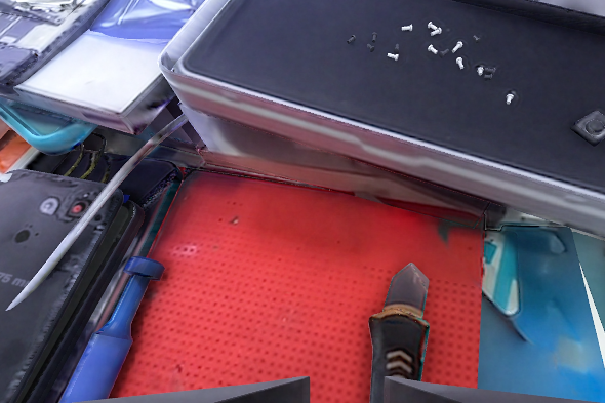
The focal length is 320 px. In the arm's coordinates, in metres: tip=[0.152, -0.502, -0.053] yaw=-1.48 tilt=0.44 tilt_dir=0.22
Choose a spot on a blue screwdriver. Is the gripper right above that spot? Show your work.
Blue screwdriver: pixel (111, 338)
Where the gripper would land: (353, 394)
Error right in the image ≈ -0.103 m
Error up in the image ≈ 0.021 m
Image right, in the arm's axes = (cos(yaw), sin(yaw)) = (cos(-1.48), sin(-1.48)) = (0.091, -0.996)
Image up, in the arm's axes = (-sin(yaw), cos(yaw)) = (0.996, 0.091)
Move = error right × image right + error up × image up = -0.103 × (0.091, -0.996) + 0.021 × (0.996, 0.091) = (0.012, 0.104) m
New position = tip + move = (0.152, -0.502) + (0.012, 0.104) = (0.164, -0.398) m
Length of the move = √(0.012² + 0.104²) = 0.105 m
Lined up (within 0.02 m)? 0.105 ≥ 0.02, so no
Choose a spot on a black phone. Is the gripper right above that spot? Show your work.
Black phone: pixel (89, 282)
Where the gripper would land: (353, 394)
Error right in the image ≈ -0.119 m
Error up in the image ≈ 0.046 m
Image right, in the arm's axes = (cos(yaw), sin(yaw)) = (cos(-1.48), sin(-1.48)) = (0.091, -0.996)
Image up, in the arm's axes = (-sin(yaw), cos(yaw)) = (0.996, 0.091)
Move = error right × image right + error up × image up = -0.119 × (0.091, -0.996) + 0.046 × (0.996, 0.091) = (0.035, 0.123) m
New position = tip + move = (0.152, -0.502) + (0.035, 0.123) = (0.187, -0.379) m
Length of the move = √(0.035² + 0.123²) = 0.128 m
Lined up (within 0.02 m)? 0.128 ≥ 0.02, so no
